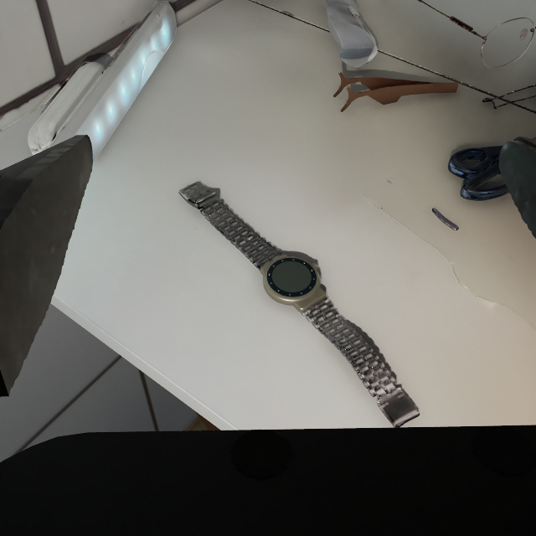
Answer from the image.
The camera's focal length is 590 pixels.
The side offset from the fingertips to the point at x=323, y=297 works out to 3.1 centimetres to the right.
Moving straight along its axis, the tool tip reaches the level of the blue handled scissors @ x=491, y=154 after 26.8 centimetres.
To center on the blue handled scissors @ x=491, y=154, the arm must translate right.
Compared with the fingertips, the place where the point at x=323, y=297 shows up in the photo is lower.
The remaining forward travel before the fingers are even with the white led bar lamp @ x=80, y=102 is 29.5 centimetres.
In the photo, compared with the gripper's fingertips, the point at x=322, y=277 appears lower.
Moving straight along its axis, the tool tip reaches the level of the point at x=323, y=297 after 15.0 centimetres.
